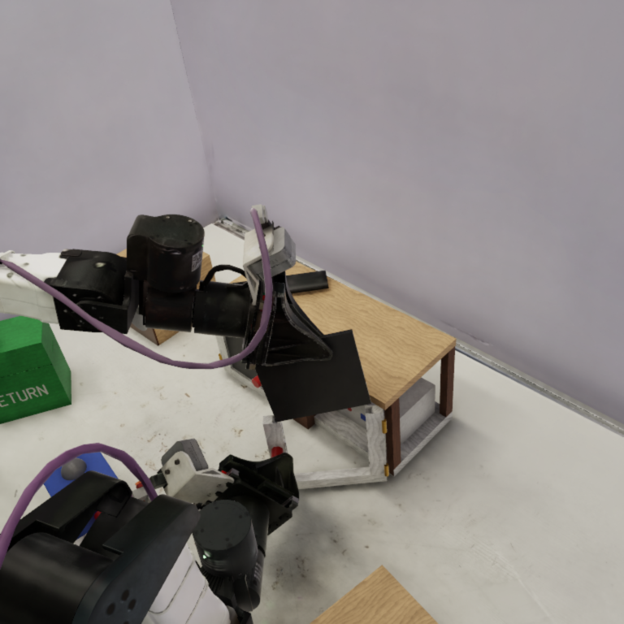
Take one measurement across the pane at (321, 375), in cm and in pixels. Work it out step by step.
Physical span: about 12.0 cm
Endpoints: (264, 391), (361, 365)
Apparent span = sqrt((361 - 264)^2 + (391 - 365)^2) = 100 px
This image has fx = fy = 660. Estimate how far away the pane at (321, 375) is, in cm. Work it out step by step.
Depth = focal length * physical span / apparent span = 660 * 12.0 / 100 = 79.2 cm
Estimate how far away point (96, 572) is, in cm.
40.0
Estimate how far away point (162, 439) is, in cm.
100.9
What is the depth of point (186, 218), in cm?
66.2
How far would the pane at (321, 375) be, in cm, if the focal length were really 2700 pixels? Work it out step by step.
Depth = focal length * physical span / apparent span = 2700 * 12.0 / 100 = 324.0 cm
